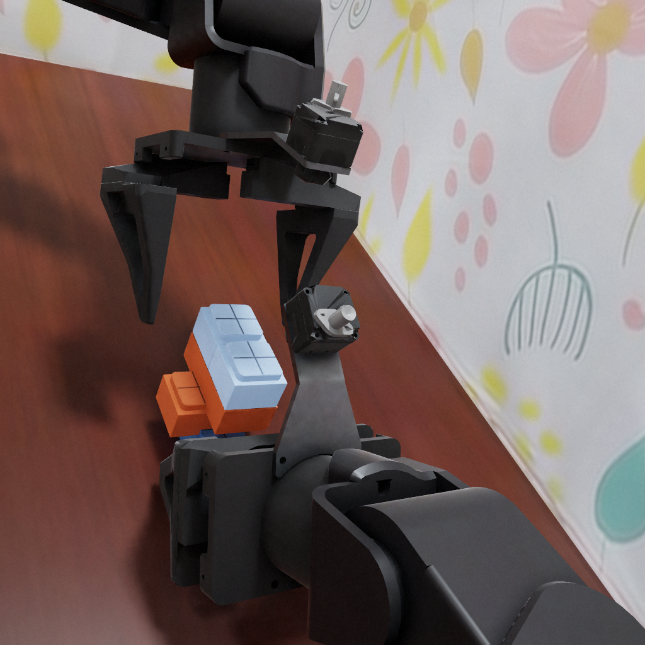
1. What depth does the camera see the spot at (x=498, y=576) at?
(A) 455 mm (B) 232 mm
(B) 232 mm
2. Tell me how far into the scene the orange long brick located at (x=191, y=415) sits, measured from the camera.
(A) 821 mm (B) 95 mm (C) 400 mm (D) 195 mm
(C) 400 mm
3. Could you estimate how far the spot at (x=201, y=39) is from the camera?
(A) 239 mm (B) 368 mm (C) 101 mm (D) 155 mm
(B) 368 mm
4. Determine whether the light blue square brick located at (x=231, y=375) is located at a distance greater than 230 mm from the camera.
(A) Yes (B) No
(A) Yes
5. Which is the closer of the two, the spot at (x=233, y=385) or the spot at (x=294, y=497)?
(A) the spot at (x=294, y=497) (B) the spot at (x=233, y=385)
(A) the spot at (x=294, y=497)
